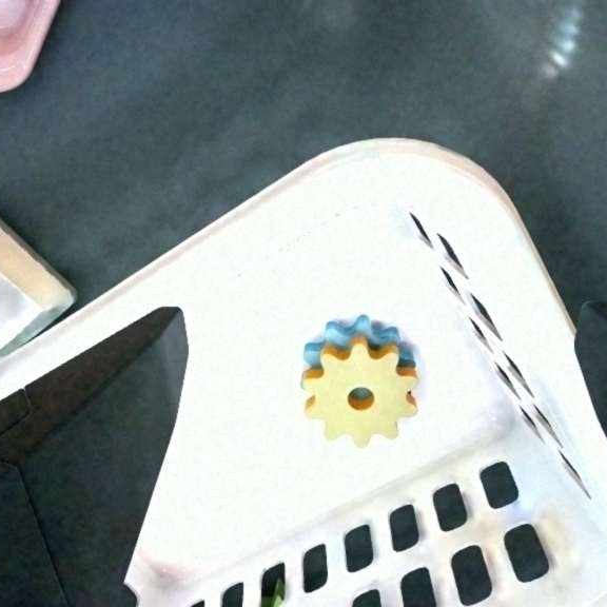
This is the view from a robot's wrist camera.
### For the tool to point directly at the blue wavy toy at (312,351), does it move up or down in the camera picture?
Down

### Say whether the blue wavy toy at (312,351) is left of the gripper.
Yes

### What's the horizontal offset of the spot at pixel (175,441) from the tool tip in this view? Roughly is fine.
Left: 0.09 m

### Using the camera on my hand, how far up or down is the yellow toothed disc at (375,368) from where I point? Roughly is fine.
Down: 0.10 m

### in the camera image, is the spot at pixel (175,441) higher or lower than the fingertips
Lower

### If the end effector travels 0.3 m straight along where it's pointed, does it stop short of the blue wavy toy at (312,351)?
No

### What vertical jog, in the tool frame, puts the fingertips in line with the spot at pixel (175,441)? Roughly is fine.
Down: 0.15 m

